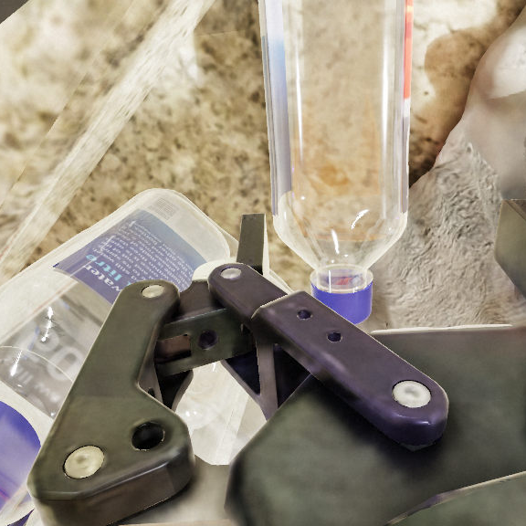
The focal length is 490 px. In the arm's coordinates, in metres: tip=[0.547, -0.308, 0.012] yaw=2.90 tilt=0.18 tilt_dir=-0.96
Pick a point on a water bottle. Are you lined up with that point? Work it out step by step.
Water bottle: at (337, 221)
Where the gripper would land: (372, 196)
Offset right in the picture ≈ -0.015 m
Offset up in the picture ≈ -0.010 m
Picture right, in the arm's axes = (cos(yaw), sin(yaw)) = (cos(2.90), sin(2.90)) = (-0.971, 0.239)
Picture up, in the arm's axes = (-sin(yaw), cos(yaw)) = (-0.239, -0.971)
Move = offset right · picture right + offset up · picture up = -0.015 · (-0.971, 0.239) + (-0.010) · (-0.239, -0.971) = (0.017, 0.006) m
Goal = tip + move = (0.547, -0.308) + (0.017, 0.006) = (0.564, -0.302) m
Length of the move = √(0.017² + 0.006²) = 0.018 m
Lined up (within 0.02 m)? 0.018 < 0.02, so yes
